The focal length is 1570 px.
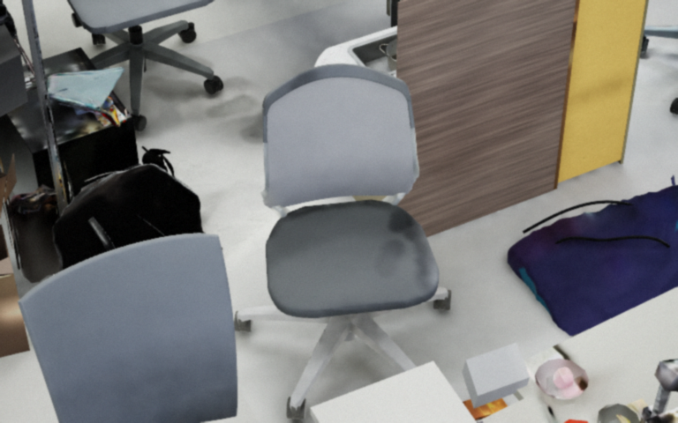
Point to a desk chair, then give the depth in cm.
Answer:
(368,118), 442.4 cm

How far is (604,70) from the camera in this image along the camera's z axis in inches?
197.95

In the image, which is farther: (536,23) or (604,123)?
(604,123)

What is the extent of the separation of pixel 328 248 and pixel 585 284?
0.891 meters

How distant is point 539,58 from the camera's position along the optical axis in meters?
4.838

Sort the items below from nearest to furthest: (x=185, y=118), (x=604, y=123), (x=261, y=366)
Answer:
(x=261, y=366) < (x=604, y=123) < (x=185, y=118)

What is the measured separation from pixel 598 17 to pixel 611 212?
613 millimetres

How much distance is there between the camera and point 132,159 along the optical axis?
16.407ft

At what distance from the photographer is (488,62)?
4.739m

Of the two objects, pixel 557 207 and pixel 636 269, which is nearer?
pixel 636 269

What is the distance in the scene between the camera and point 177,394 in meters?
3.845

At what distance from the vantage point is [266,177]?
4.420 m

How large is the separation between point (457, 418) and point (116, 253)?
0.868 metres

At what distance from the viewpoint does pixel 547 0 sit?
15.396 feet

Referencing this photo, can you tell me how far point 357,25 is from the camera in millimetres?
5970

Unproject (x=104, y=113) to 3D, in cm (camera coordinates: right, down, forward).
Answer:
(-71.3, -30.0, 479.3)

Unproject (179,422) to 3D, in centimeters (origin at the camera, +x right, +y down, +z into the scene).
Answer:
(-39.6, 52.6, 391.6)

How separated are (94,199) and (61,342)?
1.147 meters
